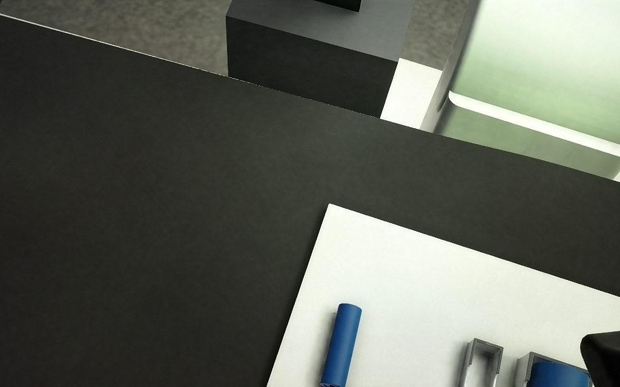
estimated depth of the spot at pixel (39, 380)	394 millimeters
further back: the spot at pixel (299, 17) or the spot at pixel (566, 344)	The spot at pixel (299, 17)
point-to-point distance the blue rod at (350, 325)–the spot at pixel (373, 3)	276 millimeters
depth reading for the blue rod at (350, 325)	402 millimeters
distance from the spot at pixel (299, 17) to the spot at pixel (566, 344)	310 millimeters
the spot at pixel (319, 90) camera range	581 millimeters
the spot at pixel (600, 325) distance from lens	431 millimeters
the spot at pixel (2, 369) depth	395 millimeters
